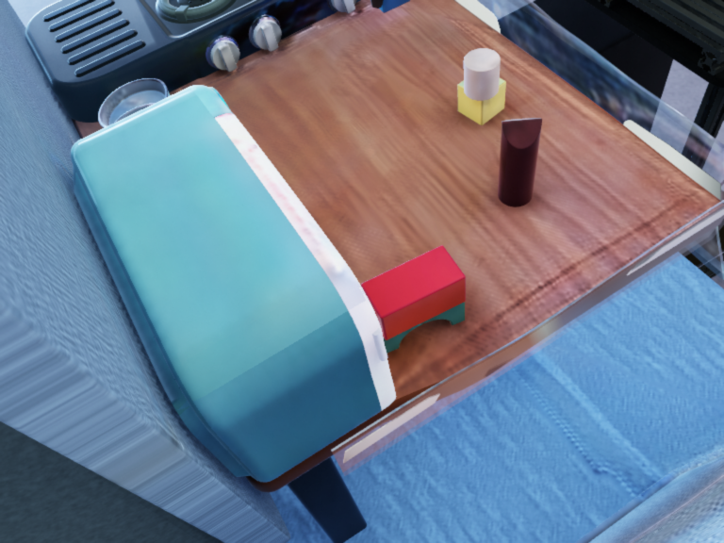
Tell me the distance from the camera to the white cylinder at (484, 65). Roughly is fine. Use a full sentence. Seen from the camera, the white cylinder at (484, 65) lies at a depth of 0.51 metres.
From this vantage point, how far off is the long red block at (411, 292)? Roughly is fine. Use a full sentence. The long red block at (411, 292) appears at a camera distance of 0.40 metres.
distance the white cylinder at (484, 65) and the stove knob at (266, 37)
Roughly is fine. Use a full sentence. The segment joining the white cylinder at (484, 65) and the stove knob at (266, 37) has a length of 0.24 metres.
Estimate the true distance between the spot at pixel (178, 484) and the dark brown pointed block at (514, 176). Roughly is fine. Use a full sentence. Between the spot at pixel (178, 484) and the dark brown pointed block at (514, 176), the distance is 0.31 metres.
Estimate the camera's range to the stove knob at (266, 37). Roughly is fine. Use a full sentence. The stove knob at (266, 37) lies at roughly 0.64 metres from the camera.
what depth is the dark brown pointed block at (514, 176) at
Roughly is fine. Use a full sentence. The z-distance from the camera to the dark brown pointed block at (514, 176) is 0.47 metres.
Which one is less deep in the scene, the spot at pixel (62, 270) or the spot at pixel (702, 191)? Use a full sentence. When the spot at pixel (62, 270) and the spot at pixel (702, 191) are compared by distance to the camera, the closer is the spot at pixel (62, 270).
